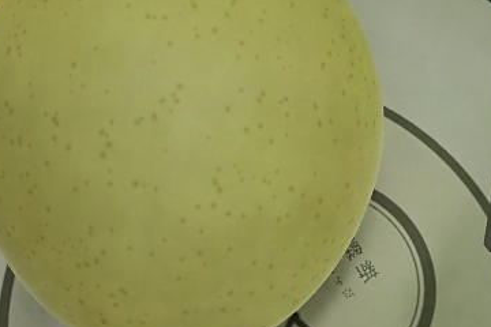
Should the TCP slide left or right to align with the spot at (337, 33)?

Confirmed: right.

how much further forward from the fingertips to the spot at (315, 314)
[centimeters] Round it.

About 4 centimeters.

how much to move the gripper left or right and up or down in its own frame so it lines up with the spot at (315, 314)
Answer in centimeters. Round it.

Go 3 centimeters right and 6 centimeters down.

